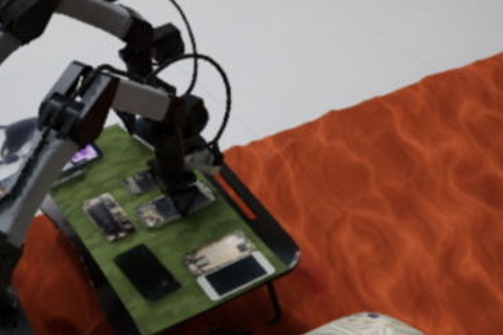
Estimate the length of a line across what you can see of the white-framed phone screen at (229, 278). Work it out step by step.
Actual size ≈ 13.8 cm
Edge pixels: (204, 291), (266, 260)
Size in pixels = √((266 - 204)² + (291 - 260)²) = 69 px
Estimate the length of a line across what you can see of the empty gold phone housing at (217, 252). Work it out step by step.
Actual size ≈ 13.7 cm
Edge pixels: (187, 267), (248, 239)
Size in pixels = √((248 - 187)² + (267 - 239)²) = 67 px
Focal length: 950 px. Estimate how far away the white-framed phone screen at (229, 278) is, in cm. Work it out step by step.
Depth = focal length · actual size / size in pixels = 950 · 13.8 / 69 = 190.0 cm
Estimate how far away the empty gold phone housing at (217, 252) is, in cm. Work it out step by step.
Depth = focal length · actual size / size in pixels = 950 · 13.7 / 67 = 194.3 cm
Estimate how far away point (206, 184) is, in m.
2.007
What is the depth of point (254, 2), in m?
3.153
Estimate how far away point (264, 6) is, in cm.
313.1
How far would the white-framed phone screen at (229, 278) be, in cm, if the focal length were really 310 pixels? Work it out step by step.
Depth = focal length · actual size / size in pixels = 310 · 13.8 / 69 = 62.0 cm
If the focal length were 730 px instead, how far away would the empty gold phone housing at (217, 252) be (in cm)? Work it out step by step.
Depth = focal length · actual size / size in pixels = 730 · 13.7 / 67 = 149.3 cm
